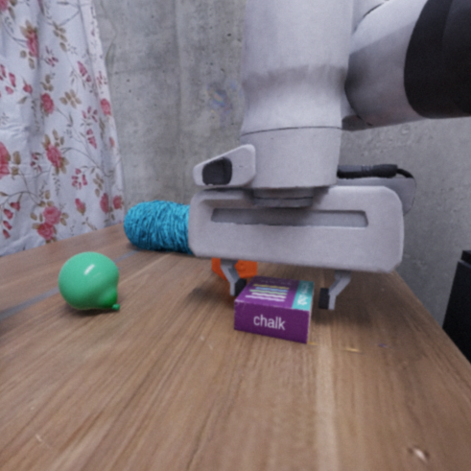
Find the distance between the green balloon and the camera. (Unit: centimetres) 32.8 centimetres
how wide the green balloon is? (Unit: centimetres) 6.7 centimetres
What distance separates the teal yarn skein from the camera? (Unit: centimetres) 59.1 centimetres
